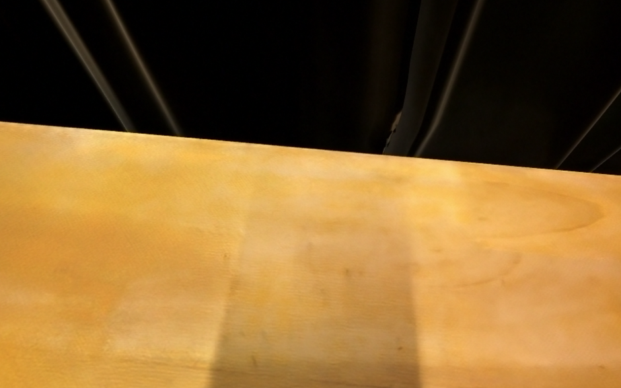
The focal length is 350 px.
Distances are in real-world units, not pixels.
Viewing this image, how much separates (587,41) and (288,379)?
0.761 feet

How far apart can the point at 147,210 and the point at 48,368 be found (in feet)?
0.301

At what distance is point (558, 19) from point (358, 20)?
4.10 inches

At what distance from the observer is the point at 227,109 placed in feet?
0.876

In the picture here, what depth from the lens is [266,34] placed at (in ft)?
0.777

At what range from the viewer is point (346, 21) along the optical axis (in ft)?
0.719

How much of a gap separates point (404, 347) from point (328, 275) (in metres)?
0.052

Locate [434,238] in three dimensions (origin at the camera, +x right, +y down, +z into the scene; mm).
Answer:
(75, 27, 210)

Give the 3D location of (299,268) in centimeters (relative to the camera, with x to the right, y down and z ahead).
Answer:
(-0.7, 4.2, 19.5)

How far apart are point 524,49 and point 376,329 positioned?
173mm

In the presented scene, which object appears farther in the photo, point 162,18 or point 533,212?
point 533,212

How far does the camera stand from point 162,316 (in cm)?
17.6

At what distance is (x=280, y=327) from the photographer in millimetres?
175

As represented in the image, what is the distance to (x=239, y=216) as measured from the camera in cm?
21.5

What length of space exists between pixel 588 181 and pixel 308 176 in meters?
0.195

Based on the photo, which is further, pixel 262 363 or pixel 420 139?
pixel 420 139

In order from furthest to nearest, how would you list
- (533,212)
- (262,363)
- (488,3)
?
(533,212)
(488,3)
(262,363)

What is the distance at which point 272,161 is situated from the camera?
24.5cm

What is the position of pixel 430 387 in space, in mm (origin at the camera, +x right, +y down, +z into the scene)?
(55, 90, 160)

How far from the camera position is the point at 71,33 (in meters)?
0.241

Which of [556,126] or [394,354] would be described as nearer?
[394,354]

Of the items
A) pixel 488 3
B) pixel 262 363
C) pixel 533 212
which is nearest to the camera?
pixel 262 363

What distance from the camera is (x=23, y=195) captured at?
220 mm
